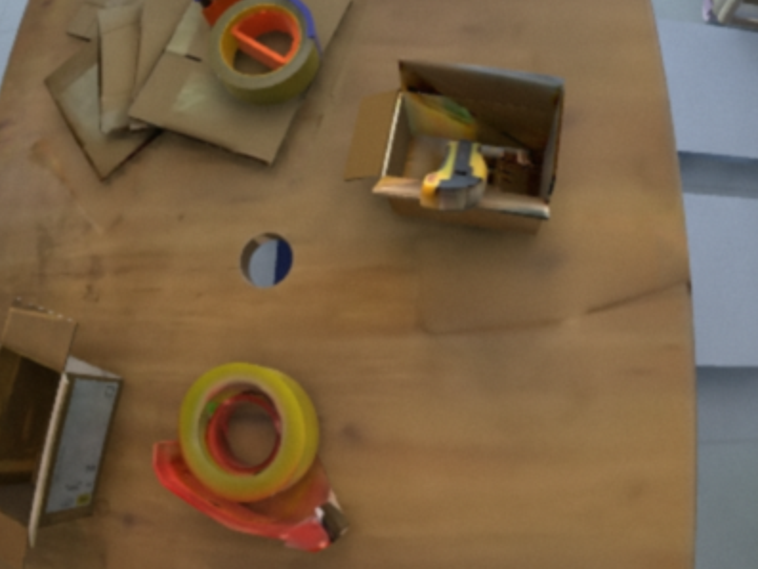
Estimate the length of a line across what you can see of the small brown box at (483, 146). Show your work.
True span ≈ 16.3 cm
Endpoints: (355, 127), (557, 157)
Apparent span = √((557 − 355)² + (157 − 127)²) = 204 px
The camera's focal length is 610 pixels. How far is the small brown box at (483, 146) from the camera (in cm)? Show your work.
Depth = focal length × true span / apparent span = 610 × 16.3 / 204 = 48.7 cm
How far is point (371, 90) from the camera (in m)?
0.559
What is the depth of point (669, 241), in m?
0.521
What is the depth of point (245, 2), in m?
0.504
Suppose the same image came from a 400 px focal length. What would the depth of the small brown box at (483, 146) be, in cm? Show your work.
Depth = focal length × true span / apparent span = 400 × 16.3 / 204 = 32.0 cm
